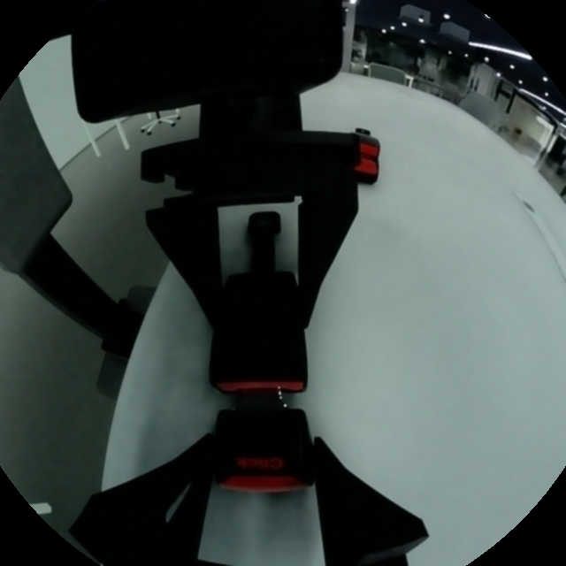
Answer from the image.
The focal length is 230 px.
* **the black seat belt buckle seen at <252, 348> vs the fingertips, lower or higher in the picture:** higher
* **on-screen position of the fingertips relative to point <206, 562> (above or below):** above
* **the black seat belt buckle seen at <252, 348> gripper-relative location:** 0 inches to the left / 2 inches up / 1 inch forward
